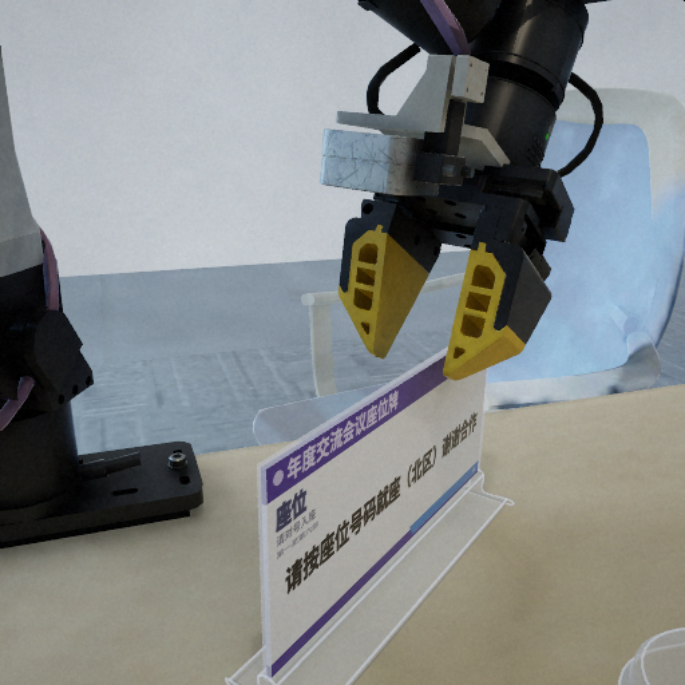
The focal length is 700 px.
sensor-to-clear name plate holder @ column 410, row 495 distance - 360 mm
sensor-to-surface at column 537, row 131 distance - 344 mm
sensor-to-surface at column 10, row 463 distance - 373 mm
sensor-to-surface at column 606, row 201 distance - 1099 mm
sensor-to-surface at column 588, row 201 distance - 1136 mm
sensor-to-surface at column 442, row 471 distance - 389 mm
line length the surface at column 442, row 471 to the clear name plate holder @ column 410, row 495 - 37 mm
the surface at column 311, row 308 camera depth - 1269 mm
